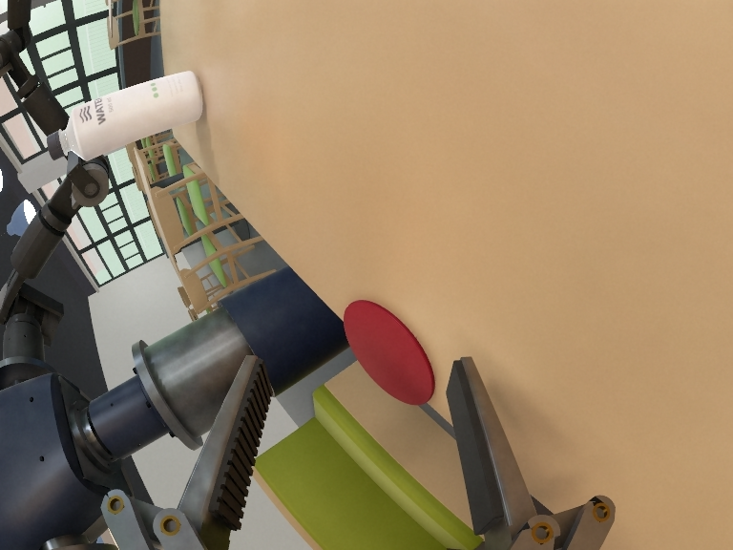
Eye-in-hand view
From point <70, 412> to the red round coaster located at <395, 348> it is 474 mm.
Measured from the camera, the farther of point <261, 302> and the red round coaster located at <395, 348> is point <261, 302>.
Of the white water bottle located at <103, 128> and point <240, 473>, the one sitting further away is the white water bottle located at <103, 128>.
